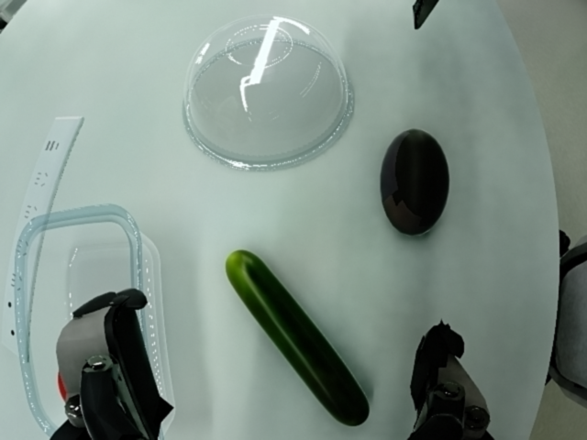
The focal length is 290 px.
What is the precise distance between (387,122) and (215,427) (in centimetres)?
31.6

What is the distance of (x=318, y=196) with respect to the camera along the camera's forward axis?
237 millimetres

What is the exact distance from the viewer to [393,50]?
27.9 cm

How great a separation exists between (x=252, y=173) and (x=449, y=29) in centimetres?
33.8

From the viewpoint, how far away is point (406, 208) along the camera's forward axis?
0.207m

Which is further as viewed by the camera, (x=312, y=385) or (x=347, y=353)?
(x=347, y=353)

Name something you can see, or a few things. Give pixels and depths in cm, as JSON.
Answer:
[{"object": "black oval dome", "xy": [415, 182], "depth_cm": 20.2}, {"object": "clear round glass bowl", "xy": [288, 114], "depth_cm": 20.1}, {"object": "green cucumber", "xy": [344, 403], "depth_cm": 16.8}]

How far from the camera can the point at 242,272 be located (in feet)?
0.632

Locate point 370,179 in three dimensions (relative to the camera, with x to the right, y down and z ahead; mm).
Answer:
(66, -35, 241)

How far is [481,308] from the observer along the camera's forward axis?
21.2 cm

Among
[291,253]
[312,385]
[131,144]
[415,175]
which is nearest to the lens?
[312,385]

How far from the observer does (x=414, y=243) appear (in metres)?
0.227

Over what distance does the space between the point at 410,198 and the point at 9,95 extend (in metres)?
0.626

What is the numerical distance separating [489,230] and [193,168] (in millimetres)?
282

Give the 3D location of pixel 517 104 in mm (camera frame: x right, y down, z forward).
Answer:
(283, -145, 265)

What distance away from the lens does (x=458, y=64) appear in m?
0.277

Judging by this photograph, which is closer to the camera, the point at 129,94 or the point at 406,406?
the point at 406,406

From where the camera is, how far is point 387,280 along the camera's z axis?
0.722 ft
